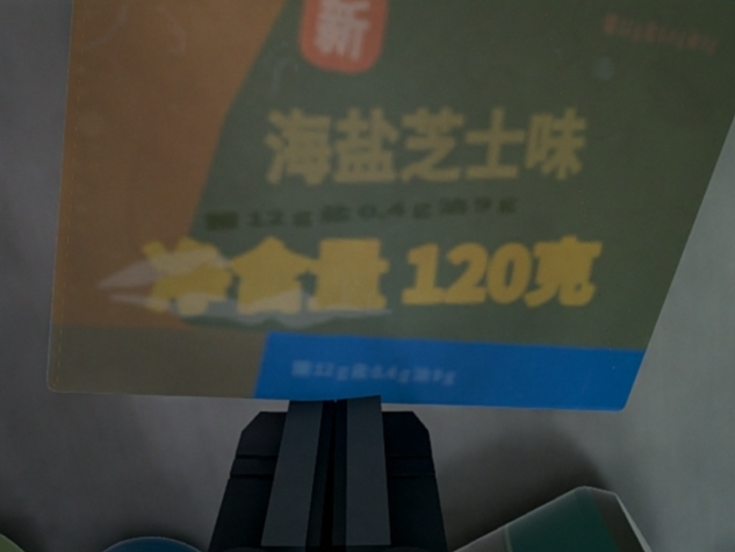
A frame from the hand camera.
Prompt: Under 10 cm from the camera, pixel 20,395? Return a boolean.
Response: false

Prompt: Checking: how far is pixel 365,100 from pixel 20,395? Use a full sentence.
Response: Going straight from pixel 365,100 to pixel 20,395 covers 14.4 cm.

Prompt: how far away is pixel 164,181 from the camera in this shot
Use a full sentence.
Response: The estimated depth of pixel 164,181 from the camera is 9.1 cm.

